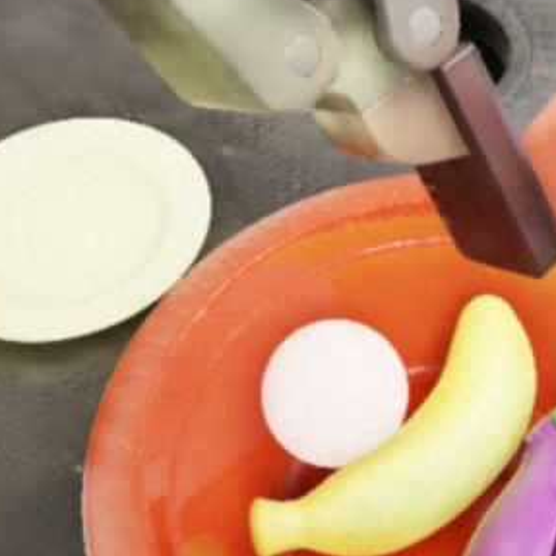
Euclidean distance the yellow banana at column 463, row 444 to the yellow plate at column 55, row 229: 0.172 m
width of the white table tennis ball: 0.039 m
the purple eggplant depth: 0.293 m
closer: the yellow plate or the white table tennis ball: the white table tennis ball
